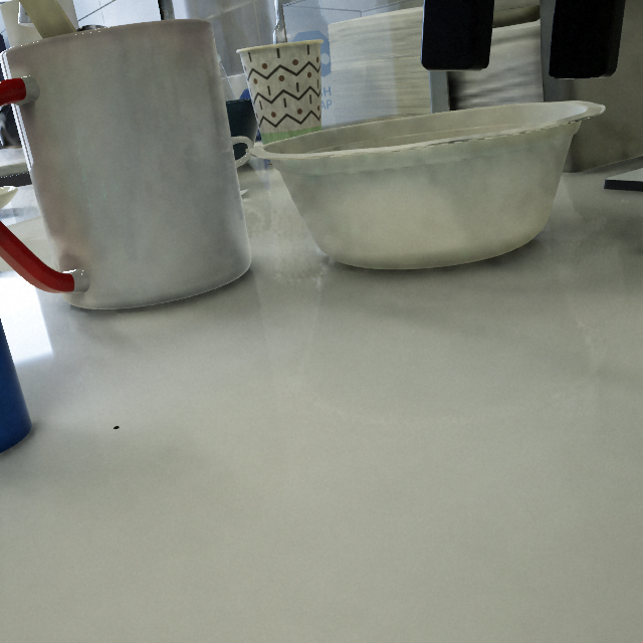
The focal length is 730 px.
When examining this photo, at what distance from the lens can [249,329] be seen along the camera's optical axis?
0.264 m

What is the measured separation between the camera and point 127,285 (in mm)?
303

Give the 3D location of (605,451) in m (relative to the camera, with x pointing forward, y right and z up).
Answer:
(0.154, 0.060, -0.027)

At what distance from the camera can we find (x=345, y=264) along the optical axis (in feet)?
1.094

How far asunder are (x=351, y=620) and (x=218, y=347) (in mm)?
144

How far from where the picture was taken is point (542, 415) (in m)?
0.173

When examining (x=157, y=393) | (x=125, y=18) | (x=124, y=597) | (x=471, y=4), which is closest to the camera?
(x=124, y=597)

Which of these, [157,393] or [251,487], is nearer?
[251,487]

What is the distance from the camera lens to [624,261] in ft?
0.916

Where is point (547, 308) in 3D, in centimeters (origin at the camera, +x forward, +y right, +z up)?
(24.1, 7.4, 0.4)

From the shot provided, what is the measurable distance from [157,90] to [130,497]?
17.9 centimetres

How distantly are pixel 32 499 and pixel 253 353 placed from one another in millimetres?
90

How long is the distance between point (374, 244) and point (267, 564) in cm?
18.2

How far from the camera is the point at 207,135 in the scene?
0.999ft

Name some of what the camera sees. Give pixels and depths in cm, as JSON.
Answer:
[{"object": "white bowl", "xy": [507, 196], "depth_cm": 28.2}, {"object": "paper cup", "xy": [273, 74], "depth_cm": 71.1}]

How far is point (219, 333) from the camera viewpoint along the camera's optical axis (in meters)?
0.265

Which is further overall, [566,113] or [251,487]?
[566,113]

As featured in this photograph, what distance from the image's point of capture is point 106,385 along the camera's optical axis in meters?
0.230
